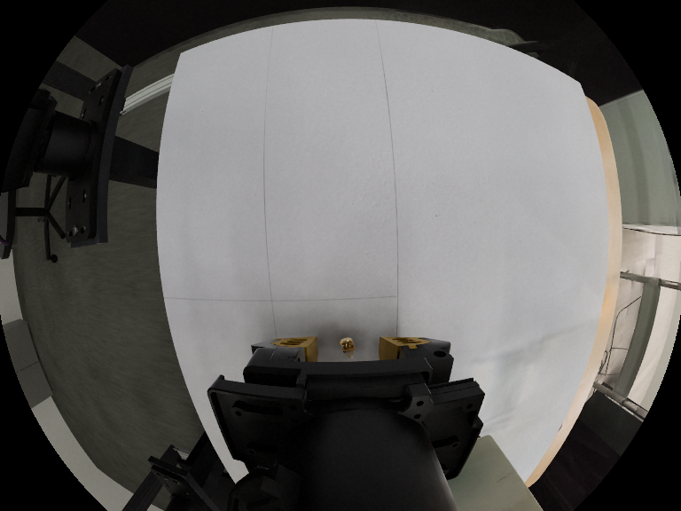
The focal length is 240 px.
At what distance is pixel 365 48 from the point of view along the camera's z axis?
147mm

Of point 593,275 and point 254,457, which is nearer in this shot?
point 254,457

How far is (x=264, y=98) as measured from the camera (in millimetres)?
152

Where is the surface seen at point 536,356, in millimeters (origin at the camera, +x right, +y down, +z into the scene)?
(203, 105, 173)

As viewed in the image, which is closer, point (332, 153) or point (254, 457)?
point (254, 457)

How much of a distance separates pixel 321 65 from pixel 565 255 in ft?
0.937

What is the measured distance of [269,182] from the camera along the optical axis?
0.159 metres

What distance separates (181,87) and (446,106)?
239mm

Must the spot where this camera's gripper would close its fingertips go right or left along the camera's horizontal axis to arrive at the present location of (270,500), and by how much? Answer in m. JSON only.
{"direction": "left", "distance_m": 0.020}

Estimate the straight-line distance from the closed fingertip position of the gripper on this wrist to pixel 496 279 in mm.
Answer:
130

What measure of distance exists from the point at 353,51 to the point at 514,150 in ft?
0.531

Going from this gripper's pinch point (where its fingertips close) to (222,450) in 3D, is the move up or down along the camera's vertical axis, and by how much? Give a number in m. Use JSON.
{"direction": "down", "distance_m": 0.160}

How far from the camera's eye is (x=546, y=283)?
6.51 inches

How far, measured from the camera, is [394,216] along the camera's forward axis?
0.528 feet

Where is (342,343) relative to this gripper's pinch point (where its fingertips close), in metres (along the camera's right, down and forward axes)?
(-0.004, -0.002, 0.003)

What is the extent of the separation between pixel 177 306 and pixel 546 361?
0.375 metres

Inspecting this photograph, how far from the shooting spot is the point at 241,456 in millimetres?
68

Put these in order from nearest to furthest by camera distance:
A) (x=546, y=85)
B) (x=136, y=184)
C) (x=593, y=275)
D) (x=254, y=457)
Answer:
(x=254, y=457) → (x=546, y=85) → (x=593, y=275) → (x=136, y=184)

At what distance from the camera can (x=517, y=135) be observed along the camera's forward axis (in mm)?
153

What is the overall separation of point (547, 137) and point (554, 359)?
0.240m

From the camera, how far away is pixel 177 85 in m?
0.149

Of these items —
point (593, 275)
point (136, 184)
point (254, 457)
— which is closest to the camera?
point (254, 457)

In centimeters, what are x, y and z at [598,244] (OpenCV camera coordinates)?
(30.3, -1.3, 16.1)

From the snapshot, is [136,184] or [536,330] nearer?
[536,330]

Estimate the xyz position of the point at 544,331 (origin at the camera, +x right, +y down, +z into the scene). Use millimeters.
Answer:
(206, 77, 170)

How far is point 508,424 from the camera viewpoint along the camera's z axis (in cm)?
18.2

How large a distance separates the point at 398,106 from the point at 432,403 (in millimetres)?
185
